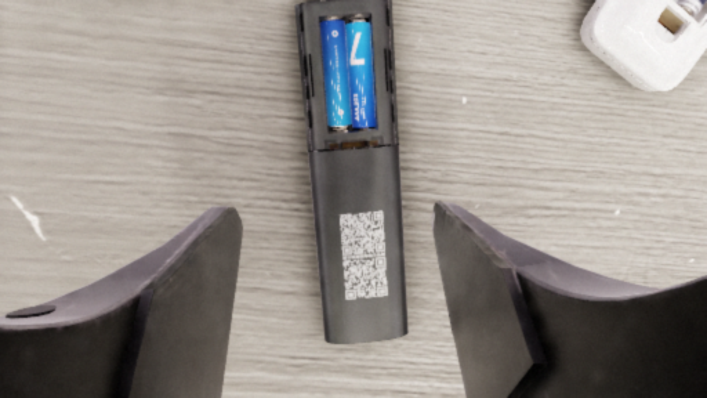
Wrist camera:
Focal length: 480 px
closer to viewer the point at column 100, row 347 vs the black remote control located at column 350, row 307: the point at column 100, row 347
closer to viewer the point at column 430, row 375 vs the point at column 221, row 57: the point at column 221, row 57
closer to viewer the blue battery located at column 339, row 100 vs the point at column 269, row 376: the blue battery located at column 339, row 100
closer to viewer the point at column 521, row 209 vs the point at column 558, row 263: the point at column 558, row 263
